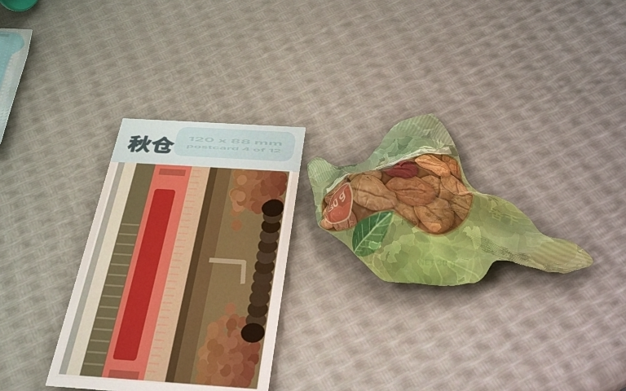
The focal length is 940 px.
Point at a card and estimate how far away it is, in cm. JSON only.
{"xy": [163, 298], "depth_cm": 40.3}
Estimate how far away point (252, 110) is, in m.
0.46
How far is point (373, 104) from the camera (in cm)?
45.9
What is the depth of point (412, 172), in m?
0.40
